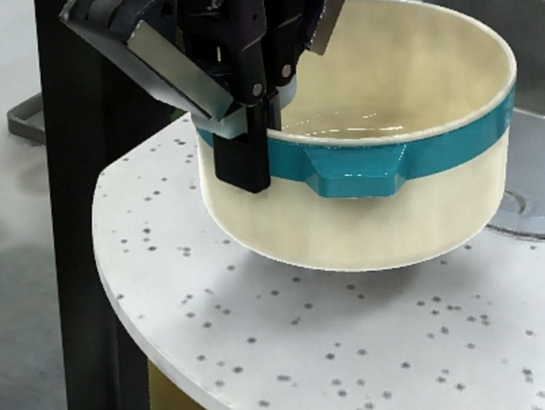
The camera is separated from the spot at (192, 41) by 544mm.
From the viewpoint of this photo, the spot at (448, 218) is 582mm away.
The distance of the spot at (382, 164) from the spot at (280, 164) is about 40mm.
The depth of the spot at (382, 164) is 544mm.
The camera sees the spot at (364, 395) at a depth of 585mm.
The spot at (286, 60) has a depth from the camera of 551mm.
